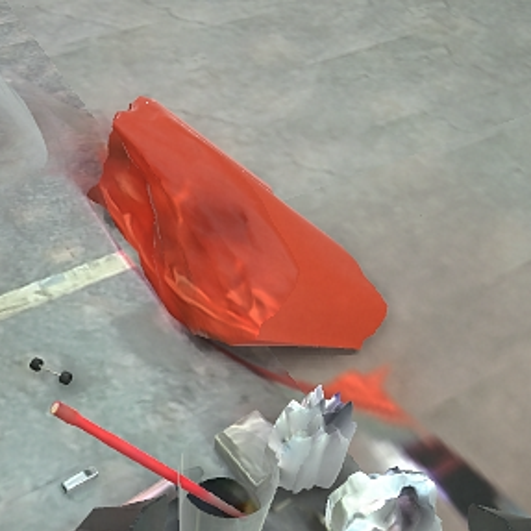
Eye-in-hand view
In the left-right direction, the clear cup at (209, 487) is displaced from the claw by 2 inches to the left.
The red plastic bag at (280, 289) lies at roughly 21 inches from the camera.
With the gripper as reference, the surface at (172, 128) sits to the left.
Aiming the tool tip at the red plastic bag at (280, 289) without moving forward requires 1 inch to the left and 2 inches up.
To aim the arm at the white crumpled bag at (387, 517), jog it 2 inches to the right and 3 inches down.
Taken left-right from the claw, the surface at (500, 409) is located 6 inches to the right.
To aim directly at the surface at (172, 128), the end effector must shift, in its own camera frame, up.
